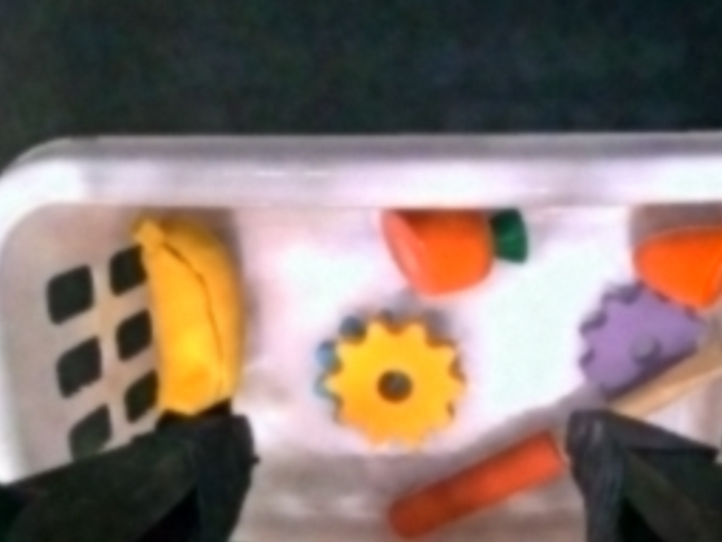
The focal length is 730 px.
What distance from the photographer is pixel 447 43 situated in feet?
0.87

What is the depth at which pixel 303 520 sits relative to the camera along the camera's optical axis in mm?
313

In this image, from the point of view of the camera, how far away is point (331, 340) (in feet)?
0.96

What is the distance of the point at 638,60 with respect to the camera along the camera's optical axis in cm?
25.9

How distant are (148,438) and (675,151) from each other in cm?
13.0

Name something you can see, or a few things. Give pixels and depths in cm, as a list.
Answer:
- toy utensil (447,509): 28.5 cm
- purple toy (664,323): 26.7 cm
- toy banana (187,297): 25.8 cm
- yellow flower shaped toy (351,379): 27.5 cm

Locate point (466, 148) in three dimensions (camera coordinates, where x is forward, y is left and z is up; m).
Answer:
(0.169, -0.025, 0.029)

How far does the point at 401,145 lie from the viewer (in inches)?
6.83

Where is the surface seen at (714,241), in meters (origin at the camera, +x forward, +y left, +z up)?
(0.229, -0.120, 0.007)

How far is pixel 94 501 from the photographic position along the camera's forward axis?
0.09 metres

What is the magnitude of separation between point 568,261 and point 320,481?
14.1 centimetres

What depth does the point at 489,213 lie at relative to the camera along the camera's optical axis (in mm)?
274

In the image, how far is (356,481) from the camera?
30.8 centimetres
